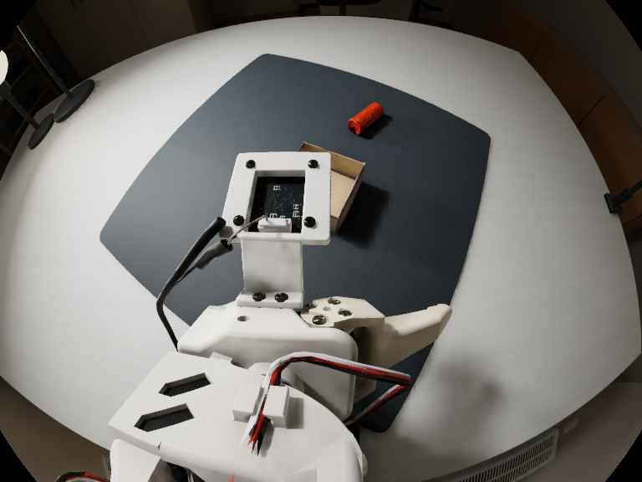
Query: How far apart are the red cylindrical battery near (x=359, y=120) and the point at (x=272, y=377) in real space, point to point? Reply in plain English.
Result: The 3D distance between the red cylindrical battery near (x=359, y=120) and the point at (x=272, y=377) comes to 27.6 centimeters.
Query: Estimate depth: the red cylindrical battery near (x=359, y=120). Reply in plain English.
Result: Relative to the camera, the red cylindrical battery near (x=359, y=120) sits at a depth of 26.8 centimeters.
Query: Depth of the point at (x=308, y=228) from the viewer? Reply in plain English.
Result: The range from the camera to the point at (x=308, y=228) is 9.4 centimeters.
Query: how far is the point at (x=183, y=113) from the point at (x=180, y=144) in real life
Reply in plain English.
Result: The Euclidean distance from the point at (x=180, y=144) to the point at (x=183, y=113) measures 7.1 centimeters.
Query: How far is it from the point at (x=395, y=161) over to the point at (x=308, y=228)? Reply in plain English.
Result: A straight line from the point at (x=395, y=161) to the point at (x=308, y=228) would be 21.6 centimeters long.
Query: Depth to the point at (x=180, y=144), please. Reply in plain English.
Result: The distance between the camera and the point at (x=180, y=144) comes out to 28.8 centimeters.
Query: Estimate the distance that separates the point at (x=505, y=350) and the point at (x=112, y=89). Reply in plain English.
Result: The direct distance between the point at (x=505, y=350) and the point at (x=112, y=89) works out to 82.2 centimeters.
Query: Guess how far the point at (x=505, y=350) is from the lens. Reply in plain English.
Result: The point at (x=505, y=350) has a depth from the camera of 20.1 centimeters.
